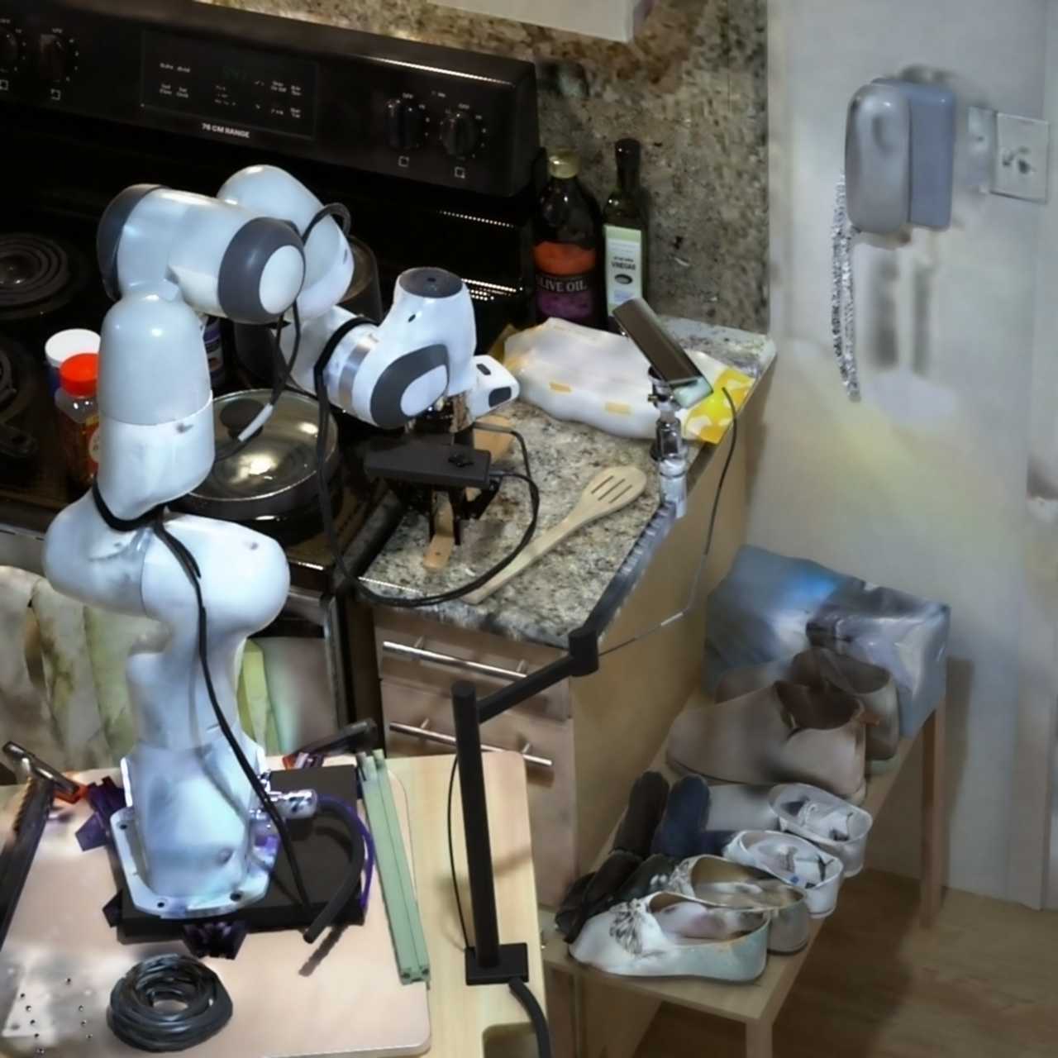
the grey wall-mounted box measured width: 0.07 meters.
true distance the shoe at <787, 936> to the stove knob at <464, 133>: 1.01 meters.
